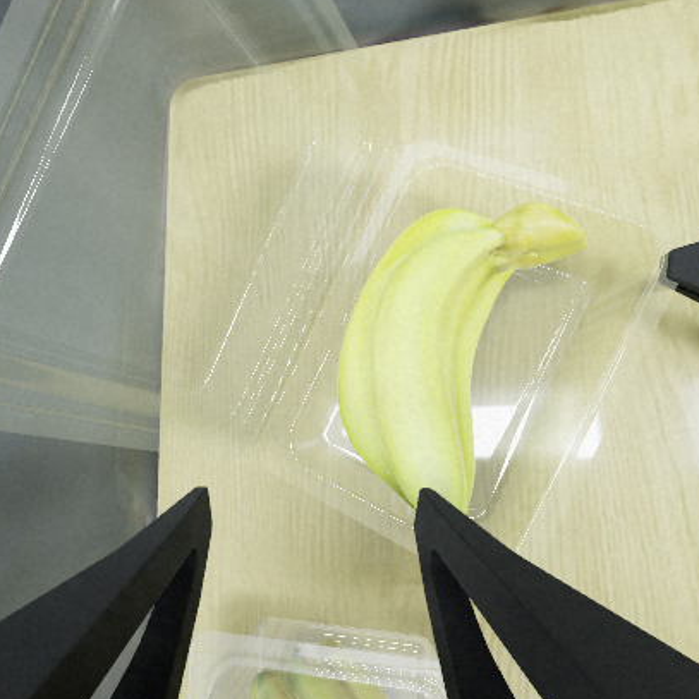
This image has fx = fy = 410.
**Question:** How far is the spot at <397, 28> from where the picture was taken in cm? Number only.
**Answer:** 32.7

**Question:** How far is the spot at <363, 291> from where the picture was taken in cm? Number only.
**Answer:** 24.2

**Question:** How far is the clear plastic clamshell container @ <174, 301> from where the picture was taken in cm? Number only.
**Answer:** 19.5

